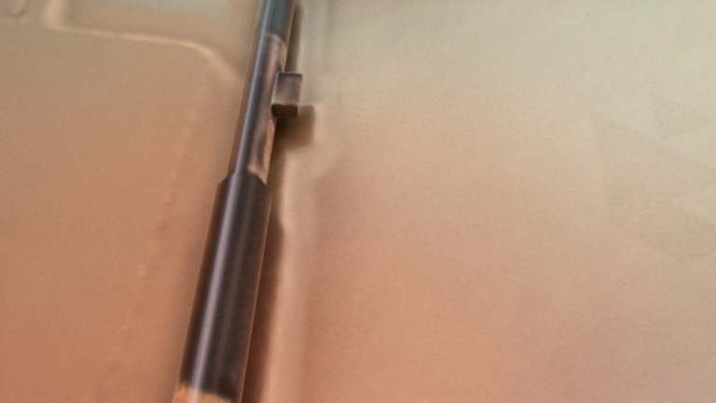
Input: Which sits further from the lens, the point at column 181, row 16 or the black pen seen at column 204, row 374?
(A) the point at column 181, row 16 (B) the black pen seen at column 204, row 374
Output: (A) the point at column 181, row 16
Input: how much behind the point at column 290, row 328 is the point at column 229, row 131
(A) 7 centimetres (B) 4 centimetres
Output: (B) 4 centimetres
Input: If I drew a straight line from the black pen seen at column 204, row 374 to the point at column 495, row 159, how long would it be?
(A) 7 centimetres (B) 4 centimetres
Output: (A) 7 centimetres
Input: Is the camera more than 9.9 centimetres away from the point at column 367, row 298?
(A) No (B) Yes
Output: (B) Yes
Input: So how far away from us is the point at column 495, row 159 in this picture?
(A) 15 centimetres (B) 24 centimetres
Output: (B) 24 centimetres
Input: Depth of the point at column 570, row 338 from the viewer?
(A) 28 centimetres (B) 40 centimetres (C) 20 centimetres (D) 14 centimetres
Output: (C) 20 centimetres
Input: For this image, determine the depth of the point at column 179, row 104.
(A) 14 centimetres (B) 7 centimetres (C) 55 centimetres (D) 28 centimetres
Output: (D) 28 centimetres
